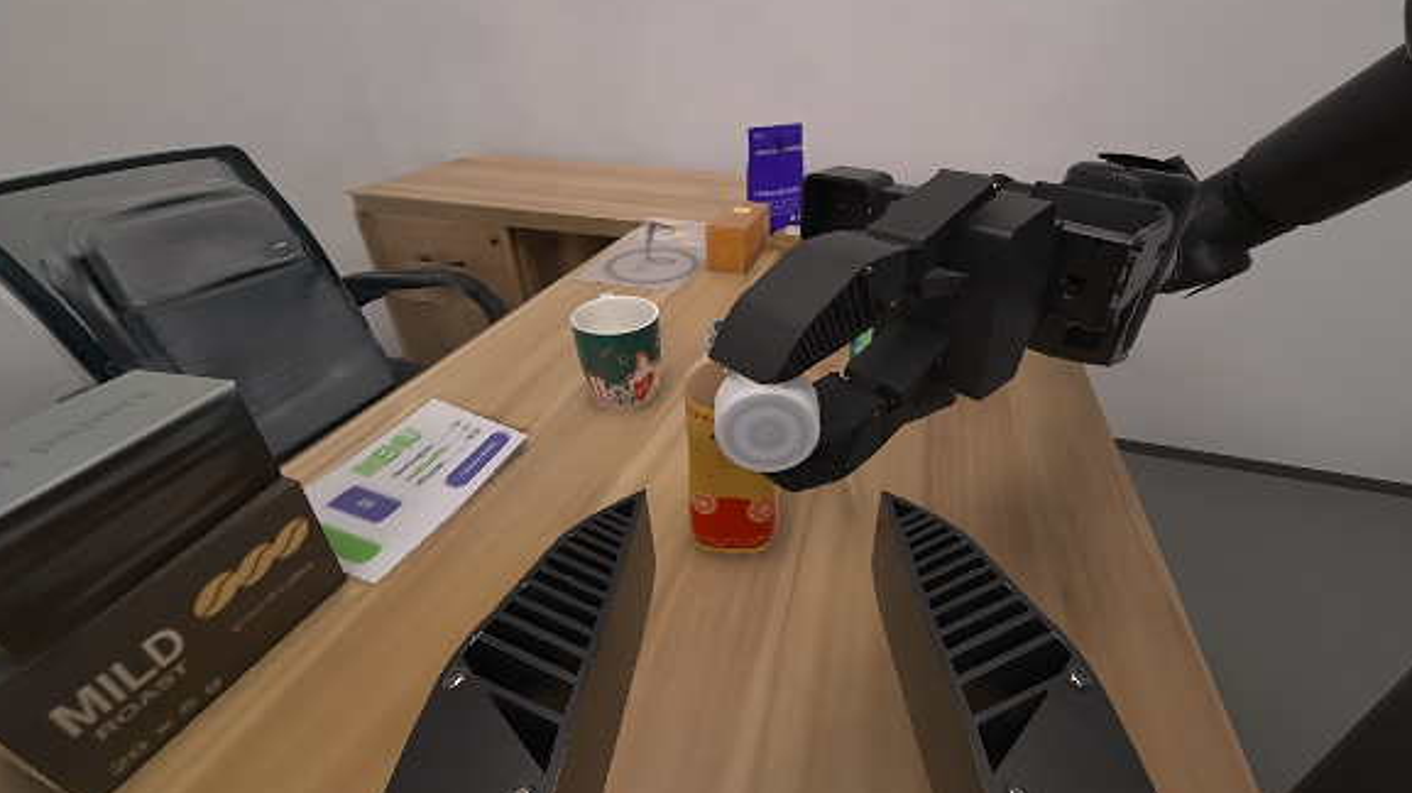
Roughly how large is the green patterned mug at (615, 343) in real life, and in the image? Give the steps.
Physical size ≈ 12.4 cm
Endpoints: (615, 296), (615, 408)
Apparent size = 408 - 296 = 112 px
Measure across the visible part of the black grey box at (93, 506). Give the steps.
Physical size ≈ 10.8 cm
Endpoints: (27, 418), (146, 577)
Apparent size = √((146 - 27)² + (577 - 418)²) = 199 px
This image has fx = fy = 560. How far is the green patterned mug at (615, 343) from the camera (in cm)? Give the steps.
Depth = focal length × physical size / apparent size = 560 × 12.4 / 112 = 62.0 cm
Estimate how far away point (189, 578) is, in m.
0.322
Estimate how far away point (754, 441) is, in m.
0.160
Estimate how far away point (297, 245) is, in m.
1.076
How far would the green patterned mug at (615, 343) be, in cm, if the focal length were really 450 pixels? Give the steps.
Depth = focal length × physical size / apparent size = 450 × 12.4 / 112 = 49.8 cm
